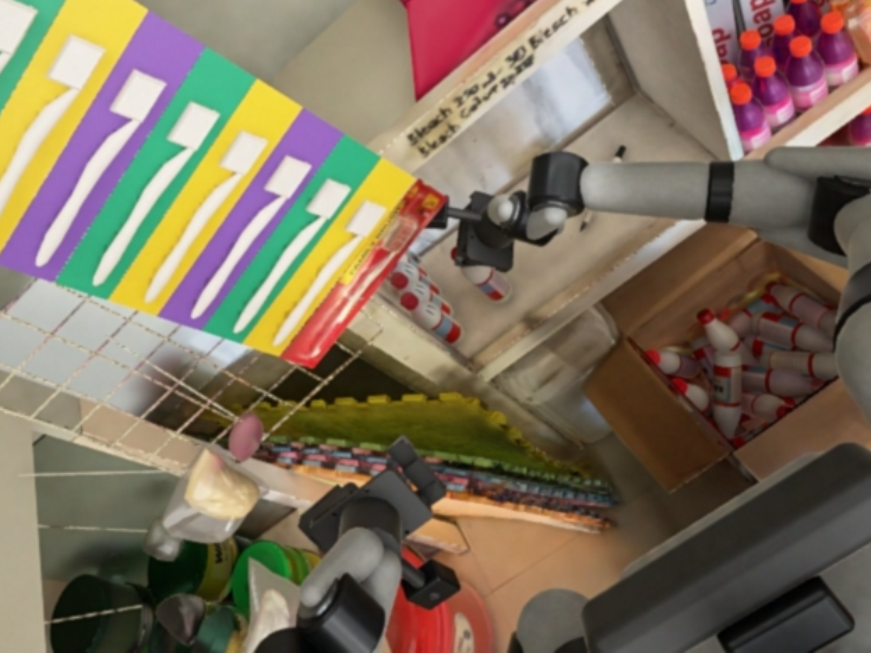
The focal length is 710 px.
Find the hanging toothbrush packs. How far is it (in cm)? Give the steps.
Location: (244, 219)
Edges: (101, 298), (228, 60)
Span in pixels = √((228 − 101)² + (298 − 60)²) = 270 px
Actual span ≈ 23.2 cm
Depth = focal length × actual span ÷ span in pixels = 710 × 23.2 ÷ 270 = 61.0 cm
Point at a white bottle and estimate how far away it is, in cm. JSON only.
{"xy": [722, 395], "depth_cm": 111.6}
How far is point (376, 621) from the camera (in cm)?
55.8
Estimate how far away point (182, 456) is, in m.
0.881
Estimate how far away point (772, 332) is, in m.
1.147
